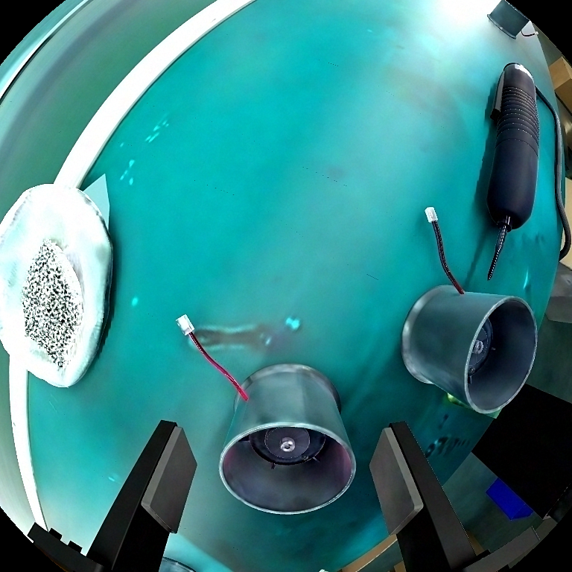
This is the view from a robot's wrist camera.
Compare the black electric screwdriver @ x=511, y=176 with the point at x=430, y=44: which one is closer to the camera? That would be the black electric screwdriver @ x=511, y=176.
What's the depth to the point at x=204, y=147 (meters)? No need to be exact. Roughly 0.12 meters.
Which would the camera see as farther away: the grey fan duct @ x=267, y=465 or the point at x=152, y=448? The grey fan duct @ x=267, y=465 is further.
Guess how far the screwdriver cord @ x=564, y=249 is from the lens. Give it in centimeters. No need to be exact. Estimated at 12 centimeters.
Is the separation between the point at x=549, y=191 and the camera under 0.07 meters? no
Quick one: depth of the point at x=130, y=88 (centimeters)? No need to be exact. Depth: 12 centimeters.
